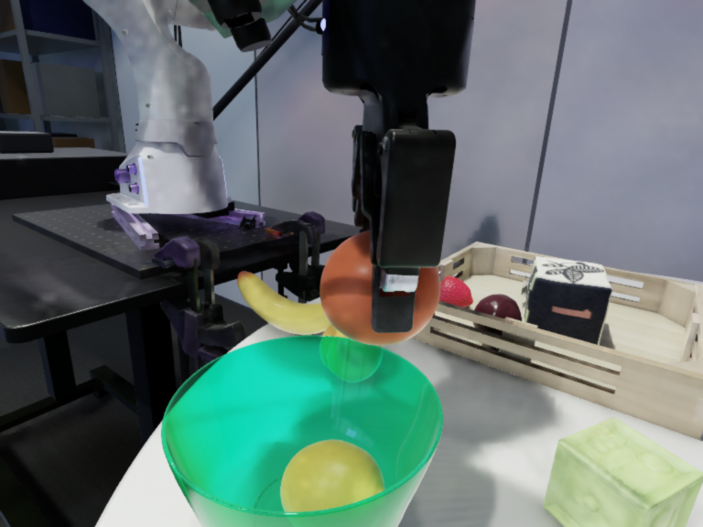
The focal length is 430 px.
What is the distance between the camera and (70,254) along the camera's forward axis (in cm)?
61.8

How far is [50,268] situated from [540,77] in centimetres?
125.0

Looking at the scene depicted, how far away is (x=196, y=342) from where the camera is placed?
540mm

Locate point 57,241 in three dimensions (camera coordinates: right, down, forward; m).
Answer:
(-0.467, -0.036, 0.679)

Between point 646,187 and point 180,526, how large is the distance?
1279mm

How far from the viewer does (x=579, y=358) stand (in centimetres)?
45.1

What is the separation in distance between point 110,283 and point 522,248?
117.4 cm

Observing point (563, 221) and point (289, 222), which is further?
point (563, 221)

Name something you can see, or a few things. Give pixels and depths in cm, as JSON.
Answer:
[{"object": "yellow toy banana", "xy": [308, 317], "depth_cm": 45.1}]

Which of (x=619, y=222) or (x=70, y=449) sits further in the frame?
(x=70, y=449)

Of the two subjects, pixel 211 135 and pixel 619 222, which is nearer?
pixel 211 135

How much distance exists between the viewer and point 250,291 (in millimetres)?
512

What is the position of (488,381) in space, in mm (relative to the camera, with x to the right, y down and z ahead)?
(132, 114, 414)

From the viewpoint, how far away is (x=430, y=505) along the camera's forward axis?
0.275 metres

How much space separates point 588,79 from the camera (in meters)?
1.141

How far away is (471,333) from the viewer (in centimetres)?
44.1

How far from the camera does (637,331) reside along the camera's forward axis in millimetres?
517

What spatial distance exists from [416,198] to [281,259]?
0.509m
